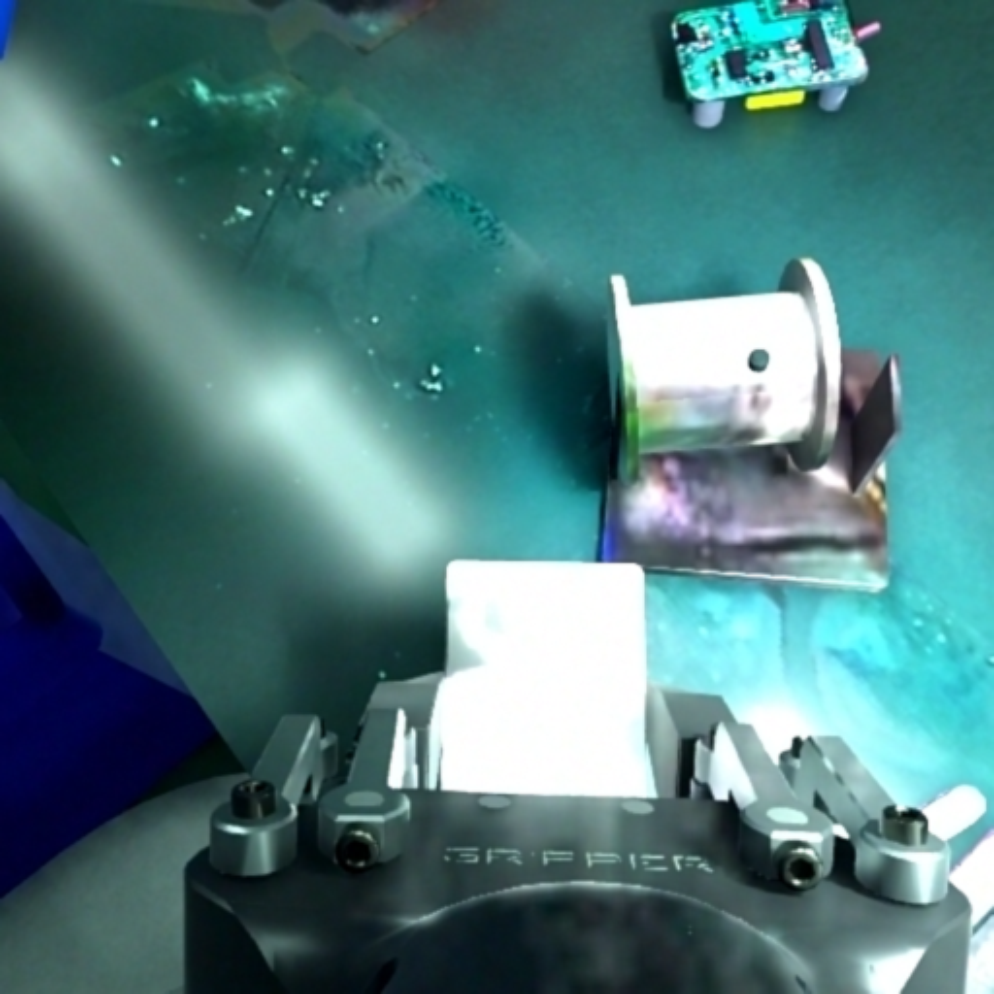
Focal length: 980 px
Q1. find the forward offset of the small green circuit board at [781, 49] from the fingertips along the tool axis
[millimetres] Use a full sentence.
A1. The fingertips would come level with the small green circuit board at [781, 49] after a forward move of 135 millimetres.

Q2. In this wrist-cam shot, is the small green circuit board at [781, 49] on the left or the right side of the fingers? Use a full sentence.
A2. In this image, the small green circuit board at [781, 49] sits on the gripper's right.

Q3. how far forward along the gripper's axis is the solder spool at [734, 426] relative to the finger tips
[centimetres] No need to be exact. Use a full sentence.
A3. In the gripper's forward direction, the gap from the tips to the solder spool at [734, 426] measures 4 centimetres.

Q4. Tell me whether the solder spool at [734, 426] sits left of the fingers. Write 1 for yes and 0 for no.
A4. 0

